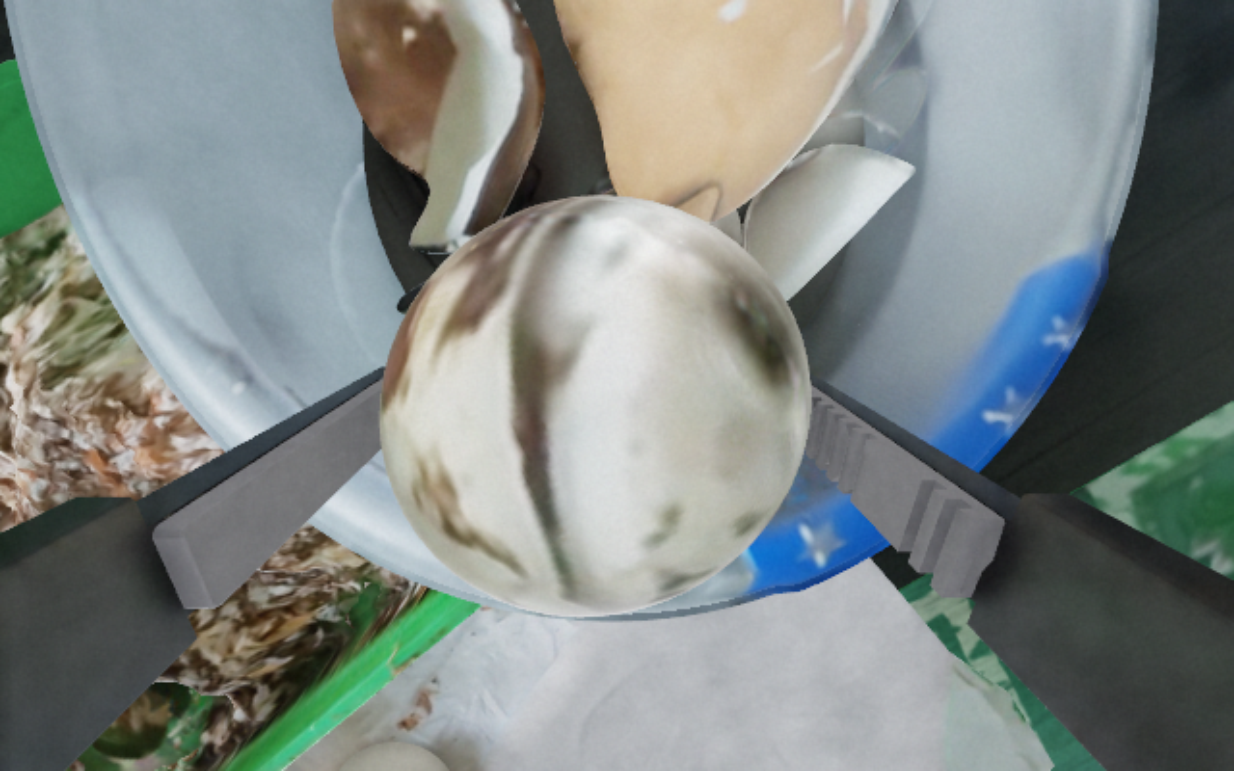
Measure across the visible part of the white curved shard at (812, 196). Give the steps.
True size: about 4.6 cm
Opposite edges: (785, 169), (851, 235)
Size in pixels = sqrt((851 - 785)^2 + (235 - 169)^2) = 93 px
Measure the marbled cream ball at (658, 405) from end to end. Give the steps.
True size: about 6.8 cm
Opposite edges: (380, 405), (811, 405)
Size in pixels = 811 - 380 = 431 px
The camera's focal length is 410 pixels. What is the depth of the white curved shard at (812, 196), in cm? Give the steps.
Distance = focal length * true size / size in pixels = 410 * 4.6 / 93 = 20.3 cm
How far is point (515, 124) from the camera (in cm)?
17.8
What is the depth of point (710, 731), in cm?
31.8
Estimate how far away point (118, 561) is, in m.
0.039
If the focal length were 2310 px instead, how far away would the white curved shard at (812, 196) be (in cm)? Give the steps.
Distance = focal length * true size / size in pixels = 2310 * 4.6 / 93 = 114.3 cm
